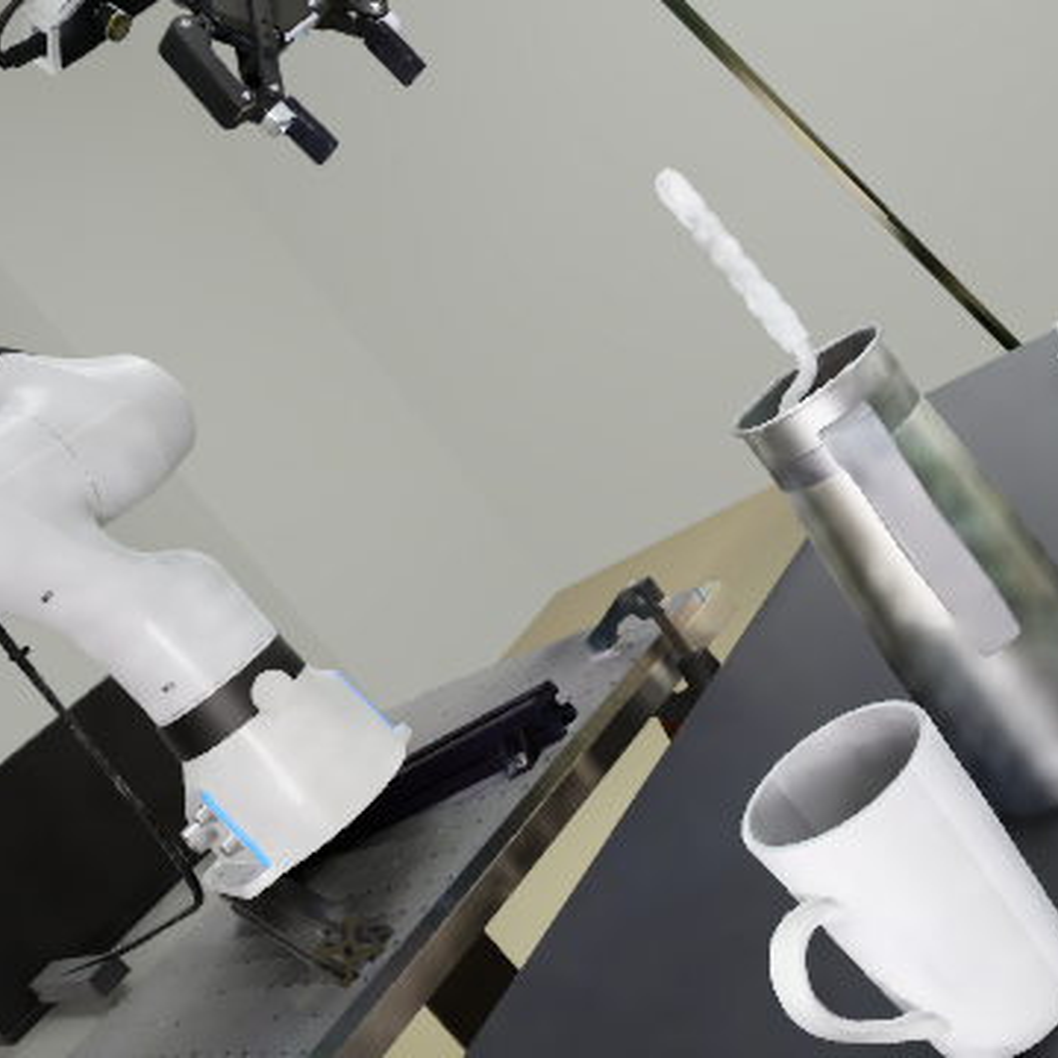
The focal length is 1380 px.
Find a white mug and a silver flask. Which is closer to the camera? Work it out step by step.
White mug: at (847, 856), depth ~ 50.0 cm
Silver flask: at (1000, 703), depth ~ 62.7 cm
Compare the depths: 50.0 < 62.7
Closer: white mug
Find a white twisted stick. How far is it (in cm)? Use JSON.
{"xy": [753, 280], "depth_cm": 64.9}
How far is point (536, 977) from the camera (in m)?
0.849
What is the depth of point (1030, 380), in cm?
121.5
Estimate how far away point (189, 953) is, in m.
1.243
